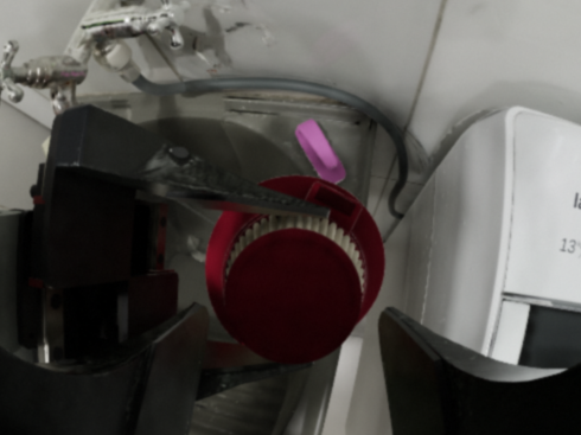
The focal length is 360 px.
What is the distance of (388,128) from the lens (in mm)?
441

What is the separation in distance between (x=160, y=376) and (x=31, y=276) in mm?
58

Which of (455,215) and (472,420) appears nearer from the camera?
(472,420)

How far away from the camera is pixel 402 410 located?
10.3 centimetres

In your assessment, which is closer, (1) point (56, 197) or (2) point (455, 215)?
(1) point (56, 197)

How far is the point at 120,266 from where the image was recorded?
137 mm

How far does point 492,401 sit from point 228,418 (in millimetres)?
455

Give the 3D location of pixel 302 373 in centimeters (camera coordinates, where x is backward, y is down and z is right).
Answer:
(-41.4, 19.1, 1.7)

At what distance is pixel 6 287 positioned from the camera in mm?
93

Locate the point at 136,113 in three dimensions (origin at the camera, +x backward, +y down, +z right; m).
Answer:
(-0.516, -0.168, -0.237)

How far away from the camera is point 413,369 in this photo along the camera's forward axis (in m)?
0.098

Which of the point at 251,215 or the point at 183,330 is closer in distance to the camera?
the point at 183,330

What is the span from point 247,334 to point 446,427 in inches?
3.06

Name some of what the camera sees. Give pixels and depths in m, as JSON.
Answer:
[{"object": "hose", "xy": [325, 91], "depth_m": 0.413}, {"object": "pink scrub brush", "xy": [317, 147], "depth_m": 0.401}]

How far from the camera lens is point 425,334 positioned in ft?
0.332

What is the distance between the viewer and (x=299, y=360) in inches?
4.91

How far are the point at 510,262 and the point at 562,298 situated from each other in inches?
2.76

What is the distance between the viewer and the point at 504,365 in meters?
0.070
